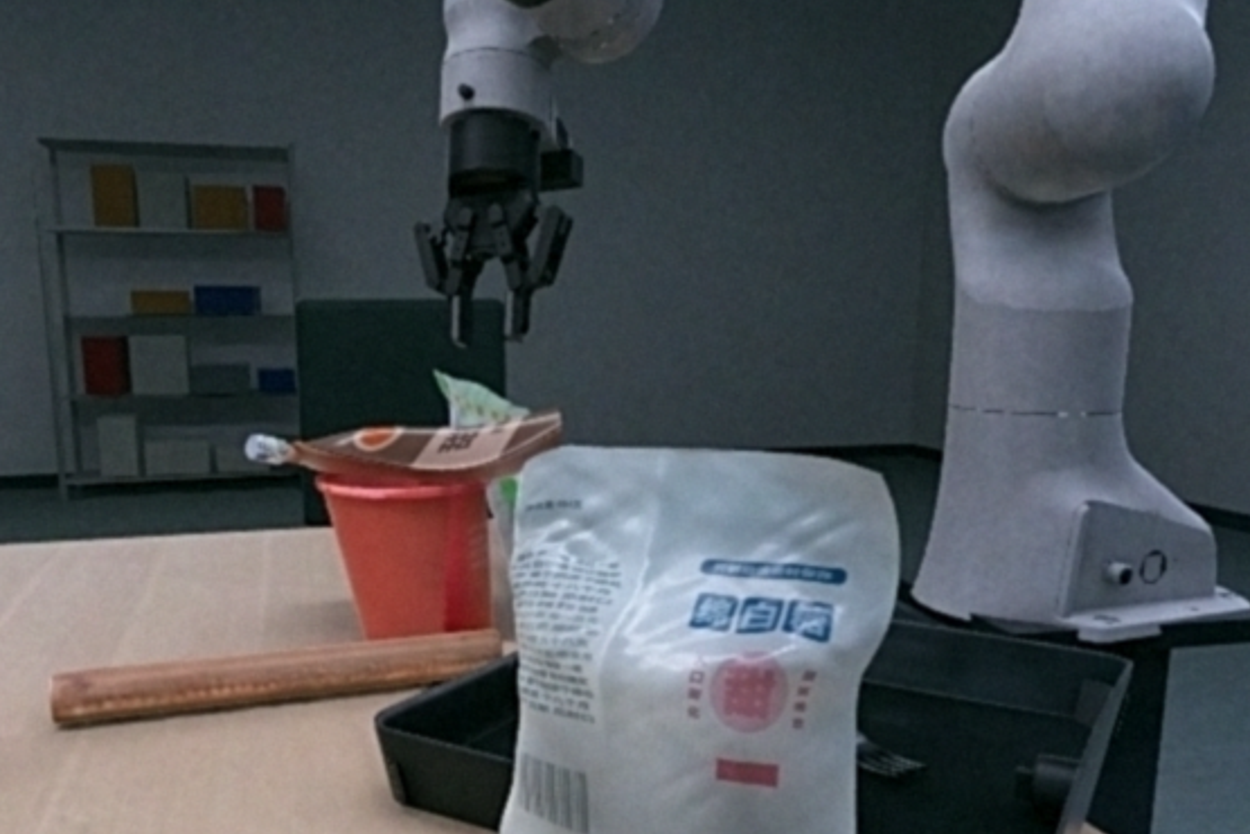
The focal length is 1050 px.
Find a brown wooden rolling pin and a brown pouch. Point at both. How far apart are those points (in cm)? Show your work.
Brown wooden rolling pin: at (235, 681), depth ~ 56.9 cm
Brown pouch: at (420, 456), depth ~ 66.7 cm
Gap in the image plane ~ 15.3 cm
Depth gap = 66.7 - 56.9 = 9.8 cm
Total distance = sqrt(gap in the image plane**2 + depth gap**2) = sqrt(15.3**2 + 9.8**2) = 18.2 cm
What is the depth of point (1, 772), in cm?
49.7
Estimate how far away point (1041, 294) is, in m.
0.67
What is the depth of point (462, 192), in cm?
84.6
